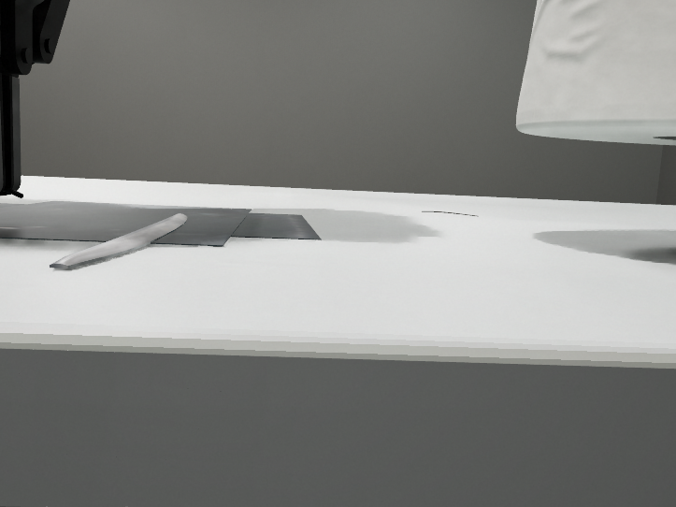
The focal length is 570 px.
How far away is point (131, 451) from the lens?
7.7 centimetres

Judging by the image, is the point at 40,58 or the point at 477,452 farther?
the point at 40,58

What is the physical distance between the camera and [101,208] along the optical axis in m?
0.268

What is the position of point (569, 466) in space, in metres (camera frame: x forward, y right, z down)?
(0.084, 0.033, 0.030)

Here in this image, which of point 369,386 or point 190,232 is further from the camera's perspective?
point 190,232

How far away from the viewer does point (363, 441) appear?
8.0 centimetres

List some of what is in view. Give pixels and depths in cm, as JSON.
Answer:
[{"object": "light grey strip", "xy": [178, 220], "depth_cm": 21.1}]

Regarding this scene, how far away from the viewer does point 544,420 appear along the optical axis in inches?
3.24

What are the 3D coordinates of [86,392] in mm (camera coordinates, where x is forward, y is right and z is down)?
(75, -34, 19)

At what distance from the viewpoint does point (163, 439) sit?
77 mm

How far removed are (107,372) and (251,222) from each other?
0.166 m

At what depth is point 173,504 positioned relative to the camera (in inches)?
3.10

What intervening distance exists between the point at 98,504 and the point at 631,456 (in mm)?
75

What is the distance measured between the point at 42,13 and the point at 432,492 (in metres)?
0.198

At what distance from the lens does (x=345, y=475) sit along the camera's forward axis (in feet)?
0.264

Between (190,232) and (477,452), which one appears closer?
(477,452)

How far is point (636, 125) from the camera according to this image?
16.2 cm
